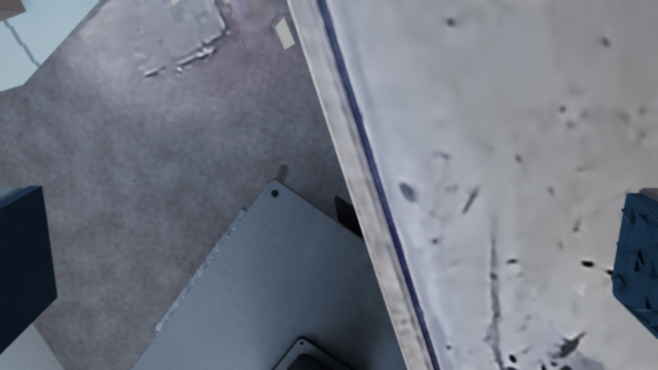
hand lined up w/ the point at (400, 65) to within 2 cm? Reply YES or NO. -> NO.
How far should the end effector advance along its axis to be level with the point at (400, 65) in cm? -> 19.2 cm.
Give the along-axis distance from the fingertip plane to the point at (319, 75). Use cm. -> 19.5 cm.
fingertips to the point at (595, 249) under 15 cm? Reply YES or NO. -> NO.
Compute the x-y correction (end-effector frame, no approach) needed to point the gripper at the point at (319, 75). Use cm. -> Left 0.7 cm, up 1.0 cm.
